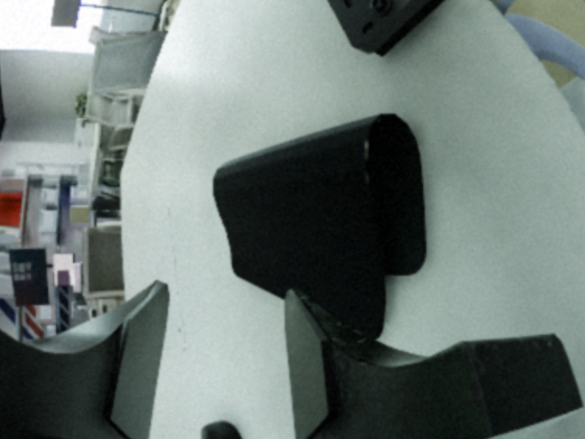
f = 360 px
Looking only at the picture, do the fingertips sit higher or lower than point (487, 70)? Lower.
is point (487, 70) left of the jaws No.
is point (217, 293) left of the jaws Yes.
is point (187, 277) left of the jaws Yes.
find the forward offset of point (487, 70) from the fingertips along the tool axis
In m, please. Approx. 0.082m.
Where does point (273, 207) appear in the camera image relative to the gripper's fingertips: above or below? Above.
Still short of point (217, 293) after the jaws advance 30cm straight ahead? No.
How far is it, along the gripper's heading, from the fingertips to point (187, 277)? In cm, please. Approx. 24.3cm.
